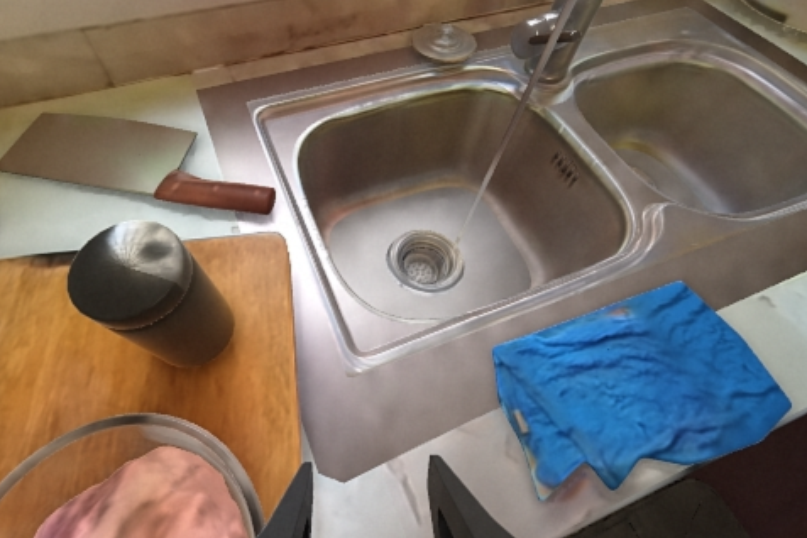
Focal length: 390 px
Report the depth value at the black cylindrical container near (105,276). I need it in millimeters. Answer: 198mm
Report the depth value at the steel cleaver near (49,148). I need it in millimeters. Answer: 415mm
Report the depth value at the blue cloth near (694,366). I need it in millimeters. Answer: 309mm
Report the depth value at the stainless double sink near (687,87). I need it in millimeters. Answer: 586mm
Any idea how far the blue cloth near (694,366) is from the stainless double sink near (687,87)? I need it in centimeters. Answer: 50.8cm
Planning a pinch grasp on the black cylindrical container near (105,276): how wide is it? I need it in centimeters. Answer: 6.2cm
